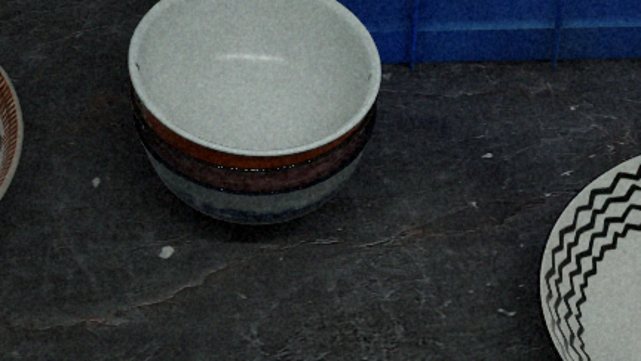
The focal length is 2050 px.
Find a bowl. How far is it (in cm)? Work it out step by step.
Location: (232, 83)
Endpoints: (129, 71), (381, 71)
Size in pixels = 381 - 129 = 252 px
True size ≈ 11.7 cm
Depth = focal length * true size / size in pixels = 2050 * 11.7 / 252 = 95.2 cm
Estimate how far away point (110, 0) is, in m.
1.12
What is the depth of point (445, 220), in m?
1.00
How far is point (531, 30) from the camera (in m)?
1.07
